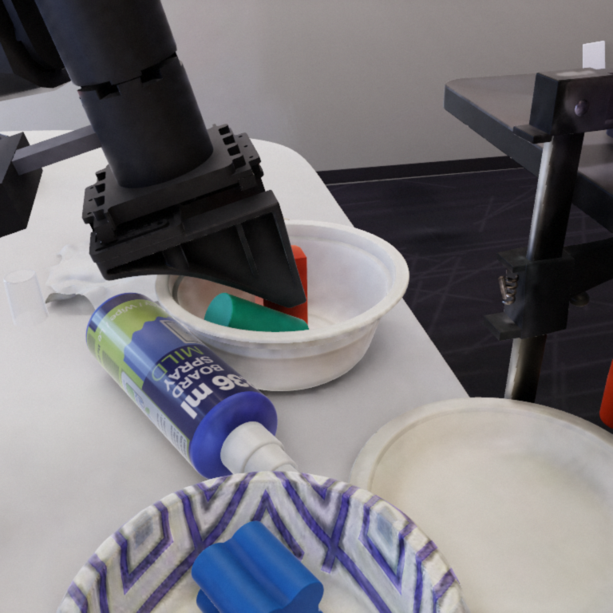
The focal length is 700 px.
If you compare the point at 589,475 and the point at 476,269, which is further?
the point at 476,269

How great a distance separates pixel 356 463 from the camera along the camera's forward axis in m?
0.345

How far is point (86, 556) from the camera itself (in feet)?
1.052

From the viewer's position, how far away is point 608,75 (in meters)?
0.295

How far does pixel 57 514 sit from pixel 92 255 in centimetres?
13.0

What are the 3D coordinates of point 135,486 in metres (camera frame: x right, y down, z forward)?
(-0.088, 0.093, 0.358)

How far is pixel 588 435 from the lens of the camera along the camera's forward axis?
14.09 inches

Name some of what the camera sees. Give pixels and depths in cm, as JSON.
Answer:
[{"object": "spray bottle", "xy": [231, 429], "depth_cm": 33.6}, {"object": "clear cylinder", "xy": [18, 293], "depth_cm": 47.8}]

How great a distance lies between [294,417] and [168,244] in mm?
123

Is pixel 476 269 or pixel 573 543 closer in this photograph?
pixel 573 543

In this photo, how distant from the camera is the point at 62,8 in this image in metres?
0.320

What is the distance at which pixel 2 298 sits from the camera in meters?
0.531

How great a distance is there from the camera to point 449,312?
6.276 ft

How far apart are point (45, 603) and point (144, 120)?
0.229m

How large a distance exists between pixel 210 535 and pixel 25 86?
0.245 meters

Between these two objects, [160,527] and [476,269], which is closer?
[160,527]

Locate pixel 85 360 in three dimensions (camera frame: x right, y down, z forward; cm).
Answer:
(-14.5, 3.5, 45.6)

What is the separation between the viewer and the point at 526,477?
352 millimetres
